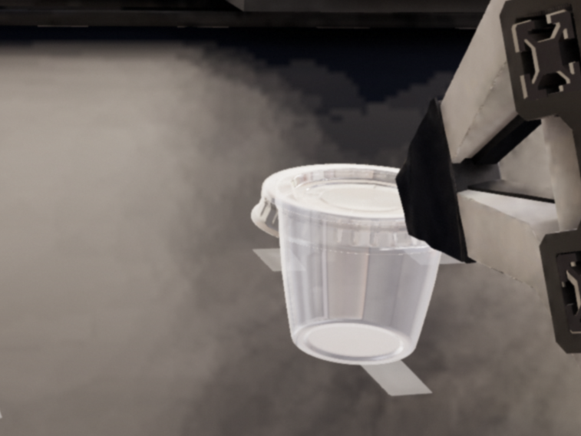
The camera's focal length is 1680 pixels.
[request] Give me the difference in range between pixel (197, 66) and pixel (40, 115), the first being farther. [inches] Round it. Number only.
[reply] 4
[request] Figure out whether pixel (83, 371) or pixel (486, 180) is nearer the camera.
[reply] pixel (486, 180)
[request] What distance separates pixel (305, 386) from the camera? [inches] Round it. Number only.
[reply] 14
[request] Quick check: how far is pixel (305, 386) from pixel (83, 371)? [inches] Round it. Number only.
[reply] 2
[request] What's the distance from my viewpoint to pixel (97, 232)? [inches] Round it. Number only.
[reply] 17
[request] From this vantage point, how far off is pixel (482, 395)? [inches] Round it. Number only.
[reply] 14
